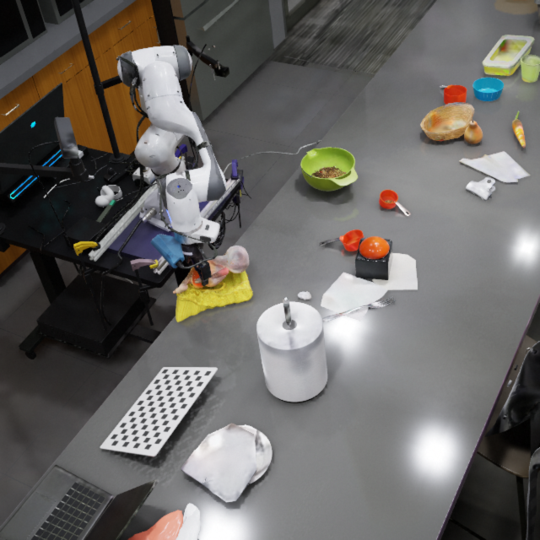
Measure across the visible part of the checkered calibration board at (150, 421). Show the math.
Real span: about 30.5 cm
Edge pixels: (126, 453), (194, 367)
Span in pixels = sqrt((194 - 126)^2 + (453 - 367)^2) = 110 px
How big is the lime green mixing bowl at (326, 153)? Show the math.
Real span: about 19.2 cm
Edge pixels: (303, 173), (355, 164)
Span in pixels = sqrt((355 - 303)^2 + (173 - 164)^2) = 53 px
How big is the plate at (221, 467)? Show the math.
Real span: about 17.4 cm
Edge pixels: (205, 438), (257, 479)
Span in pixels = sqrt((257 - 205)^2 + (479 - 438)^2) = 66 px
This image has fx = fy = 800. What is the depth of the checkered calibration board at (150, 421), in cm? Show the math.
Distance from the camera = focal length * real span / span in pixels = 800 * 30.5 / 110 = 221.8 cm
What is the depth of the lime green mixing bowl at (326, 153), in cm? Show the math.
Distance from the camera = focal length * real span / span in pixels = 800 * 19.2 / 53 = 289.8 cm
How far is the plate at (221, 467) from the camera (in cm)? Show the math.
Distance from the camera = focal length * real span / span in pixels = 800 * 17.4 / 66 = 210.9 cm
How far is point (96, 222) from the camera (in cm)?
287.5
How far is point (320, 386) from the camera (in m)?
2.119
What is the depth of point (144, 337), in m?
3.515
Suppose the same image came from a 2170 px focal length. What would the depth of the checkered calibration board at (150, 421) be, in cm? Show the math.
Distance from the camera = focal length * real span / span in pixels = 2170 * 30.5 / 110 = 601.7 cm
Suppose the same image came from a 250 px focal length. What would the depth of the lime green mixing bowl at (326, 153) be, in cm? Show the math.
Distance from the camera = focal length * real span / span in pixels = 250 * 19.2 / 53 = 90.6 cm
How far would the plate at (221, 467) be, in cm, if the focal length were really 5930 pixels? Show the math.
Distance from the camera = focal length * real span / span in pixels = 5930 * 17.4 / 66 = 1563.4 cm
